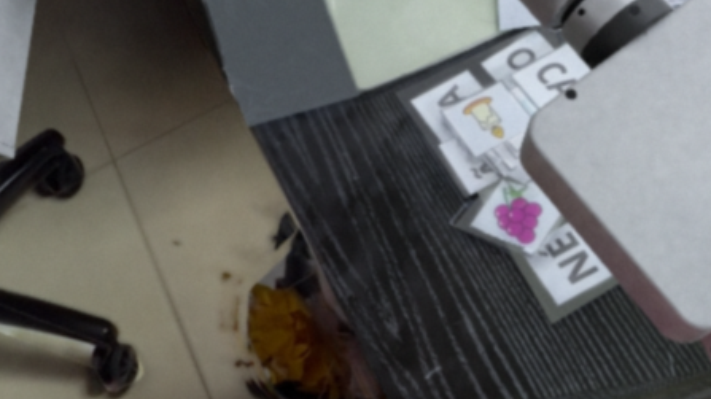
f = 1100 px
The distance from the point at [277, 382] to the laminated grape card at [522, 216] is 452 millimetres.
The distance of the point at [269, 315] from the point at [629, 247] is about 656 millimetres.
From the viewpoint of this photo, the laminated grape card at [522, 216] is 752 millimetres away.
